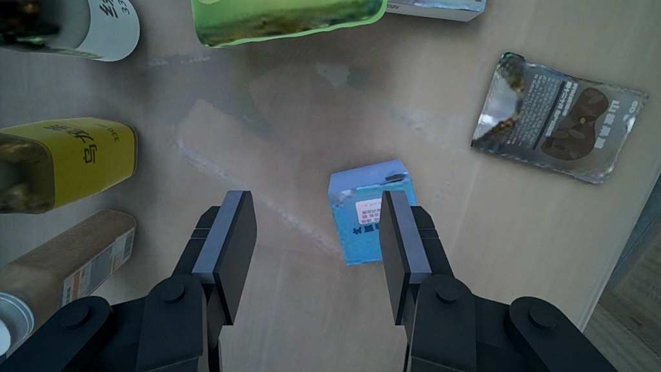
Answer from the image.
Give the lateral move that would center the gripper on the flat foil packet at (522, 95). (Unit: mm) -> 183 mm to the right
Is the surface at (344, 122) beyond where the jaws end up after a 95 mm advance along their pointing direction? -> Yes
Measured only along the gripper's pointing direction, how far away from the fingertips is the flat foil packet at (522, 95)? (Unit: mm) -> 221 mm
What advance is still needed to bring the fingertips level with the bottle at (70, 146)? (Unit: mm) -> 152 mm
How far must the arm move sideways so the gripper is aligned with the surface at (344, 122)? (Unit: mm) -> 19 mm to the right
how much do we shift the wrist sideways to center the fingers on the bottle at (70, 146)
(Unit: mm) -> 201 mm to the left
